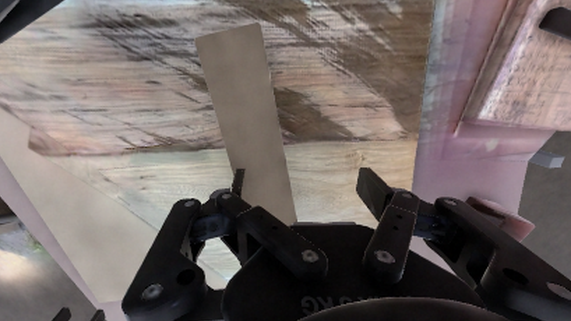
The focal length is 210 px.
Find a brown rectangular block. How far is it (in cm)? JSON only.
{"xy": [238, 62], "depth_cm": 15.8}
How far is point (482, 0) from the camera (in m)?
0.216
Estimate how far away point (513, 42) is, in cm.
21.6
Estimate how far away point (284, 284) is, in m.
0.070
